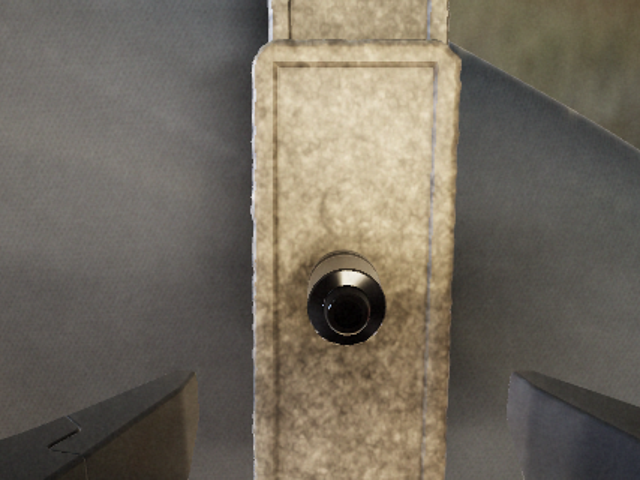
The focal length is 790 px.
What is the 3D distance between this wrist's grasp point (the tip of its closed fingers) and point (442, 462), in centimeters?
7.5

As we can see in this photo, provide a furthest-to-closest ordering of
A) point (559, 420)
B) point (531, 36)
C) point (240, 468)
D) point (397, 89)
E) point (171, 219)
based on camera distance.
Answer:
1. point (531, 36)
2. point (240, 468)
3. point (171, 219)
4. point (397, 89)
5. point (559, 420)

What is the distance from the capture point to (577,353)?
26.5 centimetres

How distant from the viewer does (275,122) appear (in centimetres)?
19.4

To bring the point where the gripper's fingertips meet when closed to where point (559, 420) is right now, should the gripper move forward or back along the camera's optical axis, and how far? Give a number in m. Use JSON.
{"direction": "back", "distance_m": 0.026}

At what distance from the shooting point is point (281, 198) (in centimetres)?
19.7

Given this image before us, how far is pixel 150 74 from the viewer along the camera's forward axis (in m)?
0.246

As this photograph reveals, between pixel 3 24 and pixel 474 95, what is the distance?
5.94 inches

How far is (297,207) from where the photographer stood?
0.648ft

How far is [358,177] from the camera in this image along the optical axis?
0.196 meters

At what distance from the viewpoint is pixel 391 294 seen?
201 millimetres

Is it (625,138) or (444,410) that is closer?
(444,410)

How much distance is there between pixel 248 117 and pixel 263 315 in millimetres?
76

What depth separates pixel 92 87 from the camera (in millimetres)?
246

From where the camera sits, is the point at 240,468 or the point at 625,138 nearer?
the point at 240,468

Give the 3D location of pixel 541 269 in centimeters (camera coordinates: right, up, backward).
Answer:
(7.3, -1.0, -26.1)

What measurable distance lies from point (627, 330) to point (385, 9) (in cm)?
13.5

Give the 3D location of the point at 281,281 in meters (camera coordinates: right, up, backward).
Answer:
(-0.010, -0.010, -0.201)

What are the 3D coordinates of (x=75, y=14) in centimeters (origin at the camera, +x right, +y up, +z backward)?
(-7.5, 6.9, -24.2)

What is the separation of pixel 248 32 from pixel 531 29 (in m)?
0.779

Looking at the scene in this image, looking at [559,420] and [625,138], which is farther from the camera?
[625,138]

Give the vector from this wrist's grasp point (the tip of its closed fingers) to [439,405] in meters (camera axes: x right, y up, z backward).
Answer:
(0.025, -0.016, -0.060)

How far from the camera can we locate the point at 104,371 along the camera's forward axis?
10.66 inches

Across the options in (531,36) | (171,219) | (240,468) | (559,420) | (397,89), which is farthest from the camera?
(531,36)

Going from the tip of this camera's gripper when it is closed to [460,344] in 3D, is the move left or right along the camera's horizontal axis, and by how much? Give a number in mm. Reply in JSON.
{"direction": "right", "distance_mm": 41}

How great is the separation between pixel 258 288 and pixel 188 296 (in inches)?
2.73
